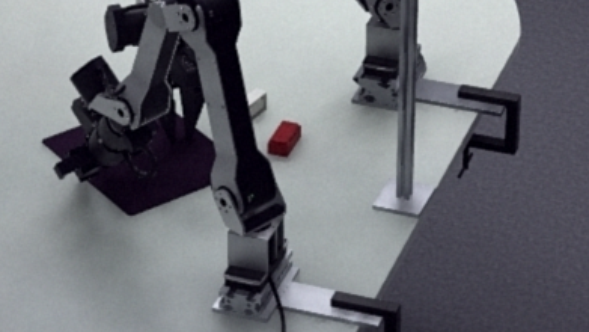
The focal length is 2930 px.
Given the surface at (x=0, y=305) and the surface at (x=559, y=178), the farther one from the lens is the surface at (x=559, y=178).
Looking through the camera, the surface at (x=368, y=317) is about 3.94 m away.
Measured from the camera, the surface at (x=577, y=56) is 6.03 m away.
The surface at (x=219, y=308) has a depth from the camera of 3.95 m.
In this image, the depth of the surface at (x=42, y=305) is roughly 3.97 m.
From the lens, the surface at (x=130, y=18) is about 4.21 m away.
